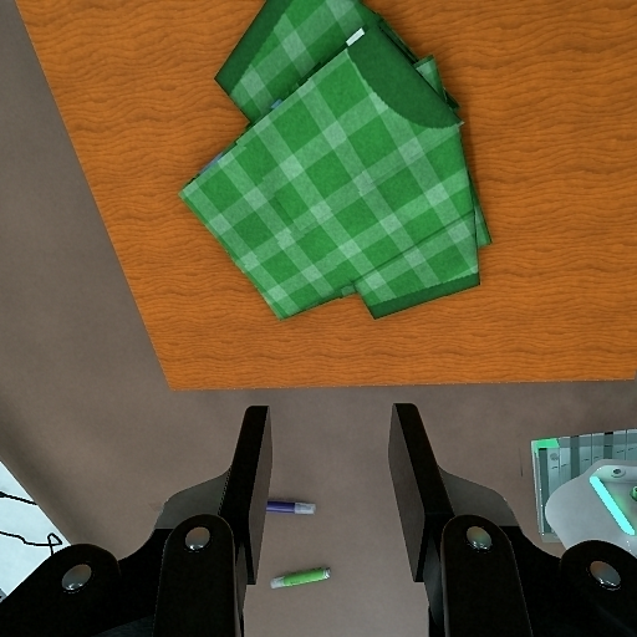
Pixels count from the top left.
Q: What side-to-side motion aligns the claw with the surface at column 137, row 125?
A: That's 158 millimetres left.
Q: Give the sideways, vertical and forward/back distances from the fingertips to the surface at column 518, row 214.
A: That's 157 millimetres right, 14 millimetres up and 240 millimetres forward.
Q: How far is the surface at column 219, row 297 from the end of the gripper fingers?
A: About 320 millimetres from the surface at column 219, row 297.
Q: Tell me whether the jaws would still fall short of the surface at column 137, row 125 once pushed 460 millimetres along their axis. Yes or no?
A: No.
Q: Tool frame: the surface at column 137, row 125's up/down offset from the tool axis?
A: Move 80 millimetres up.
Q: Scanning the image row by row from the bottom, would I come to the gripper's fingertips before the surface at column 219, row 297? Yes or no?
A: Yes.
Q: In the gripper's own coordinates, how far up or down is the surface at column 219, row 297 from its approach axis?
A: The up/down offset of the surface at column 219, row 297 from the tool axis, in the gripper's frame, is 80 millimetres down.
